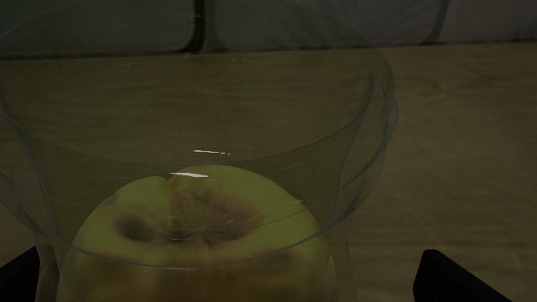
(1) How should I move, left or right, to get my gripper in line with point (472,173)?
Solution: right
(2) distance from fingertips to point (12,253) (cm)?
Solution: 12.6 centimetres
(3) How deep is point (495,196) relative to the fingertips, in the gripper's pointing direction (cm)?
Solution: 10.4 centimetres
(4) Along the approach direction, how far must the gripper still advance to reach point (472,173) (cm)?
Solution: 12.3 centimetres
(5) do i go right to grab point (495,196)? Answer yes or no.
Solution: yes
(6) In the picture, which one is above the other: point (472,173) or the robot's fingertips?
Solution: point (472,173)
